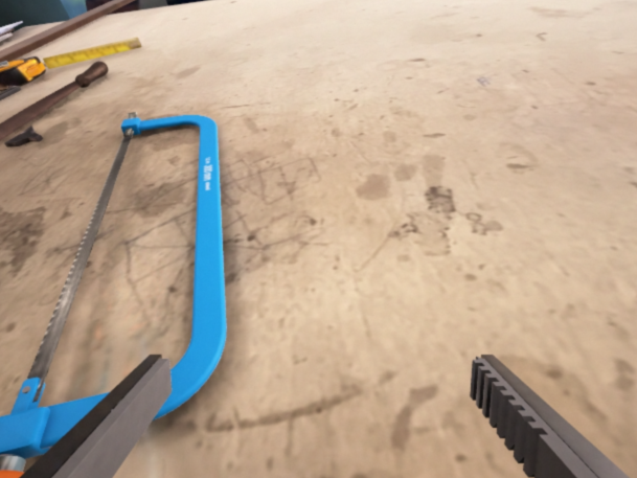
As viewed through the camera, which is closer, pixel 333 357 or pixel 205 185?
pixel 333 357

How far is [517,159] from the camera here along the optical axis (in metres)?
0.30

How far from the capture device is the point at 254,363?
19.3 centimetres

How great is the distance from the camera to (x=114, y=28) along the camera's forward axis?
2.810ft

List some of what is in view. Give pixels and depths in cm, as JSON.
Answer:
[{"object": "small dark grey bracket", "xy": [22, 137], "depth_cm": 42.9}, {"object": "blue hacksaw", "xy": [0, 449], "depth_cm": 15.3}]

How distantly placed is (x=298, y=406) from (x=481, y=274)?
134 millimetres

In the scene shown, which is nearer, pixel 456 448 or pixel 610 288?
pixel 456 448

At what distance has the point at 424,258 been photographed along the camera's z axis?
0.765 feet

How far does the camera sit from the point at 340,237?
25.5 cm

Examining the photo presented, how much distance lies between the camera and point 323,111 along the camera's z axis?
0.41m

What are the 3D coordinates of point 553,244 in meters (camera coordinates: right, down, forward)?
(0.153, 0.003, 0.230)

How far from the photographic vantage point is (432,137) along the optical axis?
0.34 m

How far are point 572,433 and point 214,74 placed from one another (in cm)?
58.6

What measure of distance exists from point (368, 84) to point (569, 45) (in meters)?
0.28

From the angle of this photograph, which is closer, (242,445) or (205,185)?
(242,445)

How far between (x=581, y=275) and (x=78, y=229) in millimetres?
370

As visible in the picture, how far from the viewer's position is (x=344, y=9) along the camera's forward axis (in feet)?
2.43

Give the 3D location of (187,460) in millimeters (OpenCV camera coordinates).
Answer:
(-60, 102, 163)
